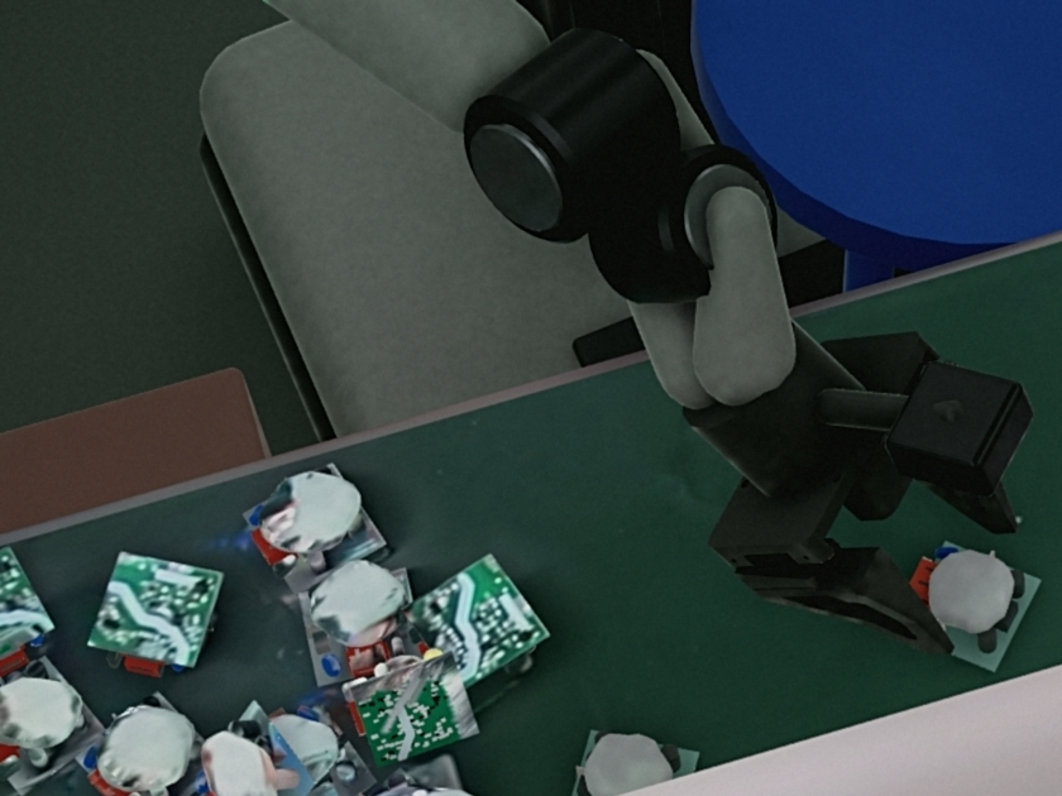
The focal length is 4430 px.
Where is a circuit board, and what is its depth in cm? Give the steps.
Pixel: (981, 590)
Opposite edges: (915, 573), (1017, 625)
Apparent size = √((1017 − 915)² + (625 − 573)²) = 114 px
Real size ≈ 4.6 cm
Depth = focal length × real size ÷ apparent size = 4430 × 4.6 ÷ 114 = 178.8 cm
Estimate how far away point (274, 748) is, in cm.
175.3
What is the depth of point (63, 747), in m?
1.796
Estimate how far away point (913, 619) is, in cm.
173.1
